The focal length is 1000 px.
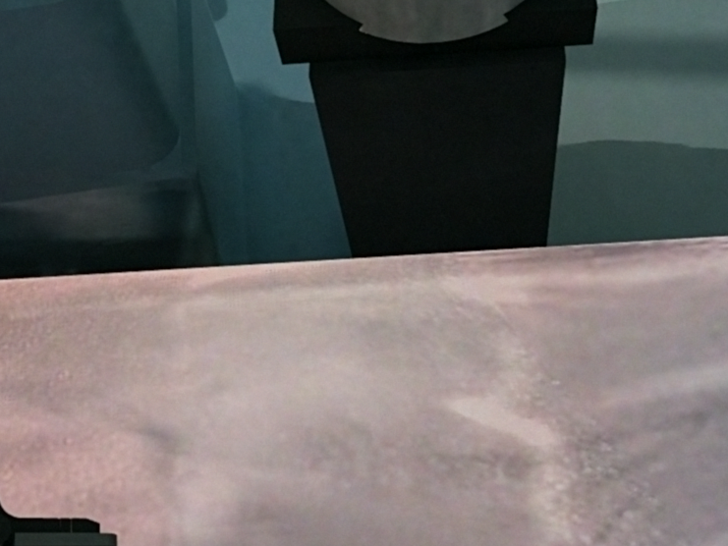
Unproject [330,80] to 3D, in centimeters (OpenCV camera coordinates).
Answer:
(-1.8, -10.6, 56.1)

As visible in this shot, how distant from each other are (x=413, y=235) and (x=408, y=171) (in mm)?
77

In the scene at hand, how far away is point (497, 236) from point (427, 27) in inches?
8.42

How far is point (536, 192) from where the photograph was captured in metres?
0.657

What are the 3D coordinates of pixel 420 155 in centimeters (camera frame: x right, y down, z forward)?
(3.5, -7.2, 62.2)

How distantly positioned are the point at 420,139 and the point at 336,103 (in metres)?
0.060

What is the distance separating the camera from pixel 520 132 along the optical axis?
600 mm

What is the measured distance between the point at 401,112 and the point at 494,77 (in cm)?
5.9

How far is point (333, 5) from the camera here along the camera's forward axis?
0.544 m

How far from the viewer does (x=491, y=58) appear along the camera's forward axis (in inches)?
21.71

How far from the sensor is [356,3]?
53.1 centimetres

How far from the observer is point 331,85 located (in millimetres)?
565

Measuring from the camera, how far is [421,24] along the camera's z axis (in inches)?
20.64

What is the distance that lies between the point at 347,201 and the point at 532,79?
0.532ft

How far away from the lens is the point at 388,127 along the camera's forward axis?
59.7 cm

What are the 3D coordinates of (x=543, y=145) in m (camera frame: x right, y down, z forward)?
(0.109, -0.077, 0.612)

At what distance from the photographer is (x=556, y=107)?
0.580 metres

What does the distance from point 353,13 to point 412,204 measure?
166mm
